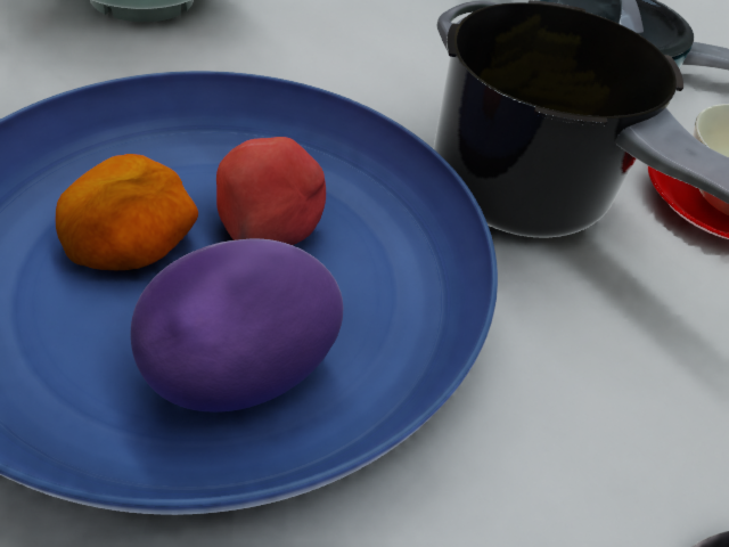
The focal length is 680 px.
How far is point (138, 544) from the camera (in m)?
0.23
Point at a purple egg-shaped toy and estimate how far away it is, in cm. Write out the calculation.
Location: (255, 341)
Edge pixels: (134, 357), (339, 289)
Size in pixels = sqrt((339 - 134)**2 + (357 - 289)**2) = 216 px
Real size ~ 7.7 cm
Distance from the camera = focal length * real size / size in pixels = 680 * 7.7 / 216 = 24.2 cm
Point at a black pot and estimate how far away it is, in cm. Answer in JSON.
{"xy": [562, 70], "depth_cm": 40.1}
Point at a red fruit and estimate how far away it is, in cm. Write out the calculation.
Location: (260, 189)
Edge pixels: (216, 190), (325, 190)
Size in pixels = 325 - 216 = 109 px
Real size ~ 5.0 cm
Distance from the camera = focal length * real size / size in pixels = 680 * 5.0 / 109 = 31.2 cm
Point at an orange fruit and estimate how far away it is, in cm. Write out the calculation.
Location: (109, 228)
Edge pixels: (63, 249), (181, 181)
Size in pixels = sqrt((181 - 63)**2 + (249 - 181)**2) = 136 px
Real size ~ 5.9 cm
Distance from the camera = focal length * real size / size in pixels = 680 * 5.9 / 136 = 29.5 cm
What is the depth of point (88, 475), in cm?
23.7
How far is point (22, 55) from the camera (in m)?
0.43
